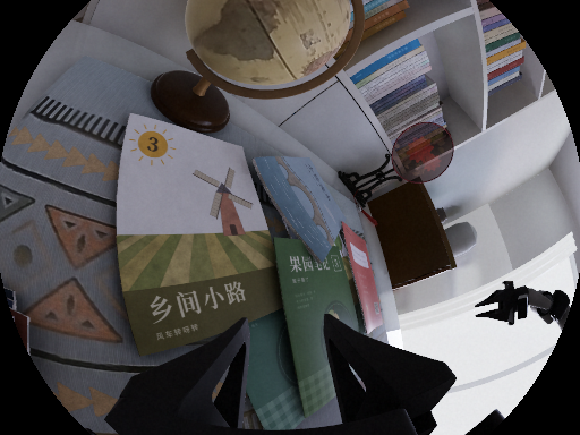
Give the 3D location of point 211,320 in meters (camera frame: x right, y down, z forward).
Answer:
(-0.066, 0.086, 0.146)

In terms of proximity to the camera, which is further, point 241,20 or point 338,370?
point 241,20

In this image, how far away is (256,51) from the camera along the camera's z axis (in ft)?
0.45

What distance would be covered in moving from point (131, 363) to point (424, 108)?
770mm

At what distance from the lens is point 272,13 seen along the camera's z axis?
0.340ft

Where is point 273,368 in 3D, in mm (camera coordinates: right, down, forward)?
(-17, 155, 168)

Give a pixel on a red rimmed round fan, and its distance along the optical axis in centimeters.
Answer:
[417, 161], 50.7 centimeters

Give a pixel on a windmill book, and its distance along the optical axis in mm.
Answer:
(178, 209), 170 mm

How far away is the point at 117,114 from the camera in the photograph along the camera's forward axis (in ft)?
0.47

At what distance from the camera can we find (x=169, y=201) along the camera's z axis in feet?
0.54

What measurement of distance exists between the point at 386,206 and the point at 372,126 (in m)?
0.38

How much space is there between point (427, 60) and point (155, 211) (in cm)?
62.2

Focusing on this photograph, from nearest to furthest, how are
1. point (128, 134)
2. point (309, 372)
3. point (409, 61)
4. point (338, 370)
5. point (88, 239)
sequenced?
point (338, 370)
point (88, 239)
point (128, 134)
point (309, 372)
point (409, 61)

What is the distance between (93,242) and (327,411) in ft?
1.09

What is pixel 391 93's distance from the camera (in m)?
0.42

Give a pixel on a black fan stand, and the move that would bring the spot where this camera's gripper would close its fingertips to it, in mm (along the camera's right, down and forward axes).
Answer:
(347, 182), offset (178, -167, 499)

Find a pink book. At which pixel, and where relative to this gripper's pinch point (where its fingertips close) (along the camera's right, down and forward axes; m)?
[360,244], offset (0.177, 0.005, 0.376)

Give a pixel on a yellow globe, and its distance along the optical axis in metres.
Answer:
(312,37), 0.133 metres

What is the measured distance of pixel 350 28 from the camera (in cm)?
27.1

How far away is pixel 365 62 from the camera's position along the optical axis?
0.31 metres

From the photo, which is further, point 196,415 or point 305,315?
point 305,315

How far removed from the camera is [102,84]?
0.429 ft
